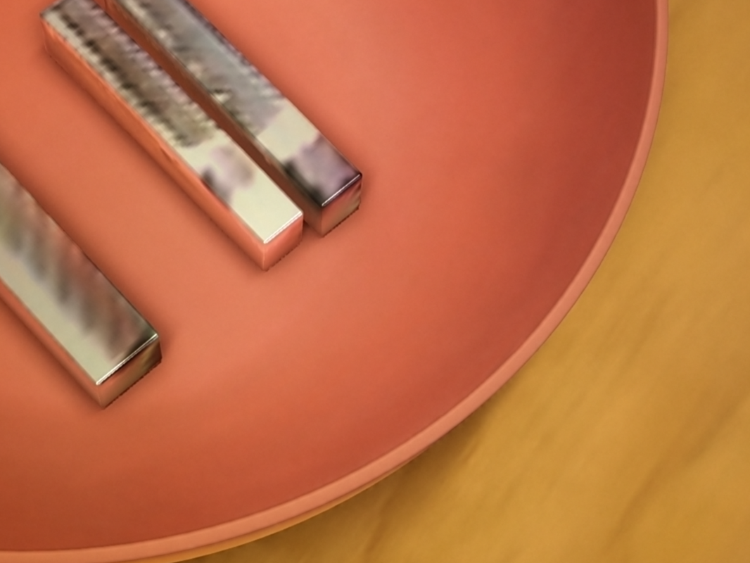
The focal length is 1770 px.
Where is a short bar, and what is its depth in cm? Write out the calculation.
Position in the image: (248, 214)
Endpoints: (50, 4), (291, 249)
Size in pixels = √((291 − 50)² + (249 − 4)²) = 344 px
Physical size ≈ 5.8 cm
Depth = focal length × physical size ÷ size in pixels = 1770 × 5.8 ÷ 344 = 29.8 cm
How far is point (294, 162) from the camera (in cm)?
29.1
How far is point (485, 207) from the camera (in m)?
0.289
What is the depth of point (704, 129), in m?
0.319
